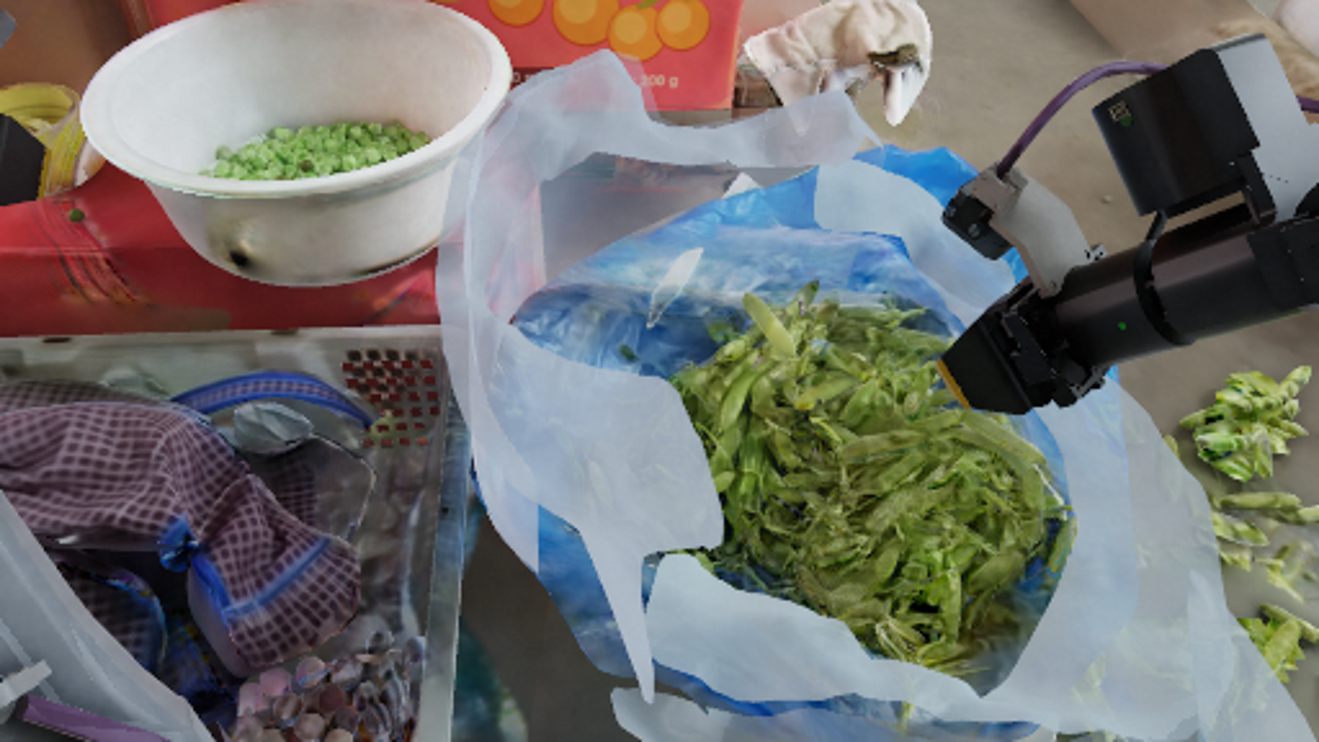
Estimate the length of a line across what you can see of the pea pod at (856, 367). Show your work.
Physical span: about 6.5 cm
Opposite edges: (808, 341), (892, 386)
Apparent span = sqrt((892 - 808)^2 + (386 - 341)^2) = 95 px
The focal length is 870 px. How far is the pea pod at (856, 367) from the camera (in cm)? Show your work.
Distance from the camera = focal length * physical span / apparent span = 870 * 6.5 / 95 = 59.5 cm
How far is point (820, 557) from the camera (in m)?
0.544
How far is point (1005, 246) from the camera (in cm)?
48.8
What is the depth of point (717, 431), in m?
0.580
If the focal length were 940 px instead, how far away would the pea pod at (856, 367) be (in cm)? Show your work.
Distance from the camera = focal length * physical span / apparent span = 940 * 6.5 / 95 = 64.3 cm
